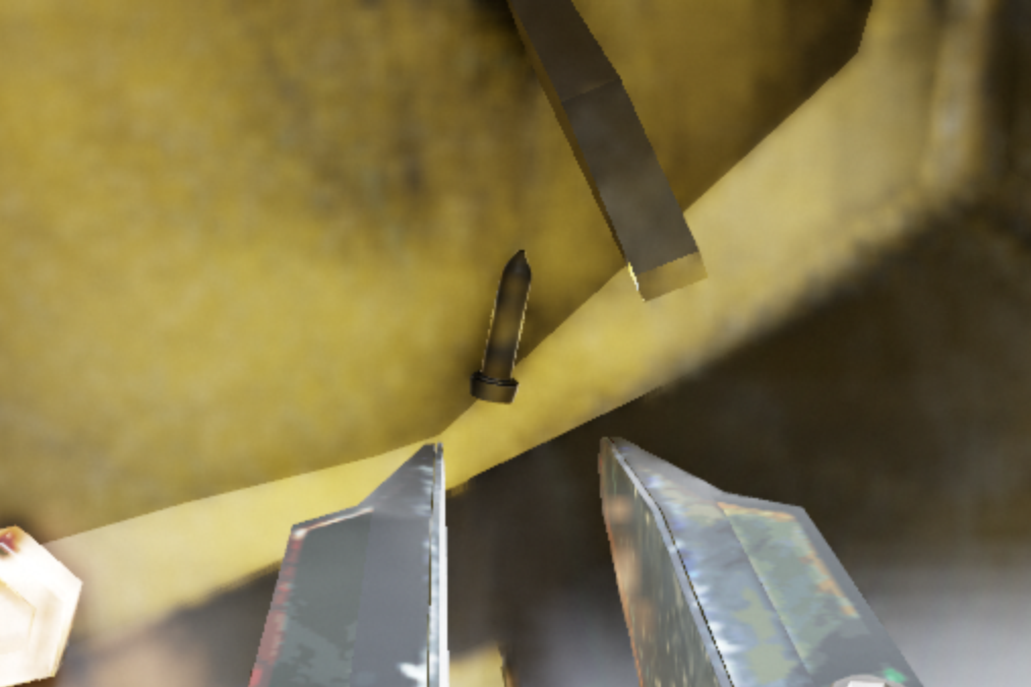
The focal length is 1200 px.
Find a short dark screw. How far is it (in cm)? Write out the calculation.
Pixel: (505, 328)
Endpoints: (491, 402), (509, 260)
Span in the image = √((509 − 491)² + (402 − 260)²) = 143 px
Real span ≈ 2.1 cm
Depth = focal length × real span / span in the image = 1200 × 2.1 / 143 = 17.6 cm
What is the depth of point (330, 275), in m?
0.171
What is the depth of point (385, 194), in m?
0.166
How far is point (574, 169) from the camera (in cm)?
16.9
